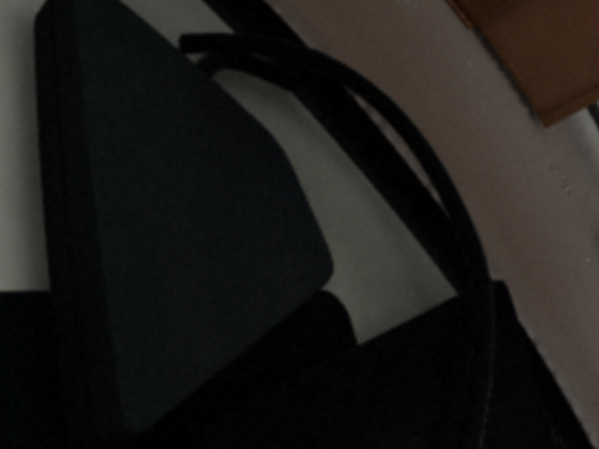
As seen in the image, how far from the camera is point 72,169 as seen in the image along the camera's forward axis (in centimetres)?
10.3

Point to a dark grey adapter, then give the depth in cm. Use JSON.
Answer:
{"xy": [136, 221], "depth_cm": 10.1}

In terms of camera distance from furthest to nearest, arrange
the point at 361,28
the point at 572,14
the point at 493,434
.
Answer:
1. the point at 572,14
2. the point at 361,28
3. the point at 493,434

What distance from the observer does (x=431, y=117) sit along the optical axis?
0.323m

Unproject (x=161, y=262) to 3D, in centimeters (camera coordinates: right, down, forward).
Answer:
(-2.4, 0.6, 10.1)

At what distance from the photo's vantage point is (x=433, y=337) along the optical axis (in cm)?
15.6

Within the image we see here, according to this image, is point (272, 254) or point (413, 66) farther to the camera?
point (413, 66)

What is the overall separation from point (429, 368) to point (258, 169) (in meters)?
0.067

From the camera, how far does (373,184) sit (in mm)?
228

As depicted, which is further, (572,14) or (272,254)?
(572,14)

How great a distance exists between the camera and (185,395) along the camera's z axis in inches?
3.67

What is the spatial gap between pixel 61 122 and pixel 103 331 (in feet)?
0.150

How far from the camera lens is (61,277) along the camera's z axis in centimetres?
10.0

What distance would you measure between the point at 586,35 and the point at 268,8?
42.8 centimetres

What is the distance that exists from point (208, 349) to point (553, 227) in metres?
0.417

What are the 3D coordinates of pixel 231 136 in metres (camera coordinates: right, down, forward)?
(-0.015, -0.020, 0.133)

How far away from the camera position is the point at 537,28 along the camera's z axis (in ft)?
1.760

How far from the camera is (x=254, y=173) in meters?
0.133
